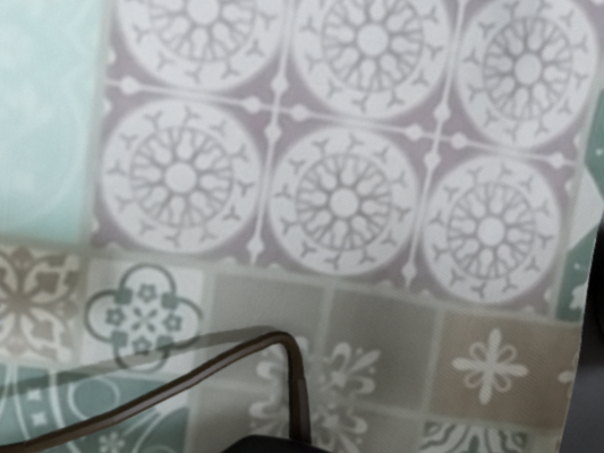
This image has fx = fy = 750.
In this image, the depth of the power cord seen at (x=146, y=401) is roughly 339 mm.
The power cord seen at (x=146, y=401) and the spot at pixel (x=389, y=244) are 141 mm apart.
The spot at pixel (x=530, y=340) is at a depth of 397 mm.
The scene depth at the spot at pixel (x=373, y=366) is 391 mm.
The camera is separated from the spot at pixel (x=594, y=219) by 388 mm.
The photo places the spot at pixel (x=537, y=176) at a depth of 381 mm.
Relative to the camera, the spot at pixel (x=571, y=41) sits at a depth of 370 mm.
